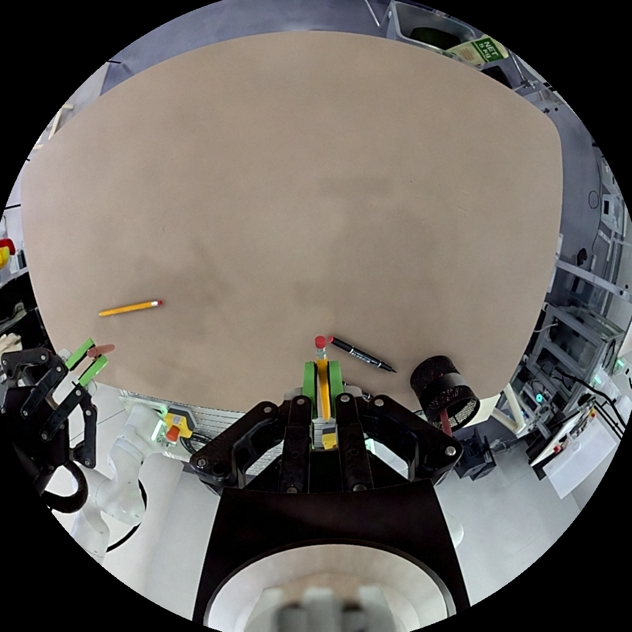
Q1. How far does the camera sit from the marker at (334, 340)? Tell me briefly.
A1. Depth: 0.298 m.

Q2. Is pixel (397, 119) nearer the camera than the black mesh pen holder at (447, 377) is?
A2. Yes

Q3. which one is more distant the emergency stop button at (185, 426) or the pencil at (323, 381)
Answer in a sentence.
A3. The emergency stop button is further.

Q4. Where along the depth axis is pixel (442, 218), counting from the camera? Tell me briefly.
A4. About 0.235 m from the camera.

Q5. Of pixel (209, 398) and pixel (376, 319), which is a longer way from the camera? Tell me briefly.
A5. Looks like pixel (209, 398).

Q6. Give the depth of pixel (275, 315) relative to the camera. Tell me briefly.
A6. Roughly 0.292 m.

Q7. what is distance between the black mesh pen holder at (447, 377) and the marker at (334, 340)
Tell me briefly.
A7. Best guess: 0.173 m.

